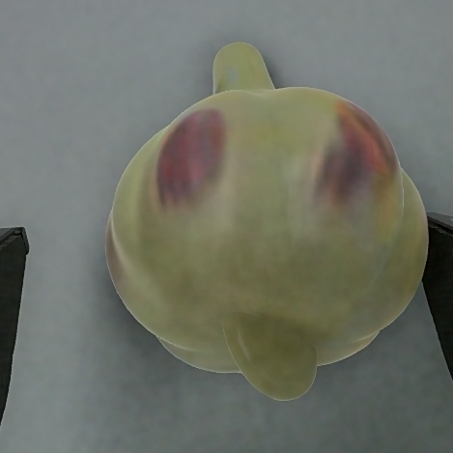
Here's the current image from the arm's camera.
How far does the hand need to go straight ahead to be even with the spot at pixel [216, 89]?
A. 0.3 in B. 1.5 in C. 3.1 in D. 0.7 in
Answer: B
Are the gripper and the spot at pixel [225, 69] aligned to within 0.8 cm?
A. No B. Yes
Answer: A
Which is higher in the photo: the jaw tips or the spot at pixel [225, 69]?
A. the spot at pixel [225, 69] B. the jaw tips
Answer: A
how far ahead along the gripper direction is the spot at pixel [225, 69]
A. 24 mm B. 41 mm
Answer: B
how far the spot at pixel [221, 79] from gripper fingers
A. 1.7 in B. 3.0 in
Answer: A
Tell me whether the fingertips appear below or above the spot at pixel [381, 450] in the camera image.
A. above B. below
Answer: A
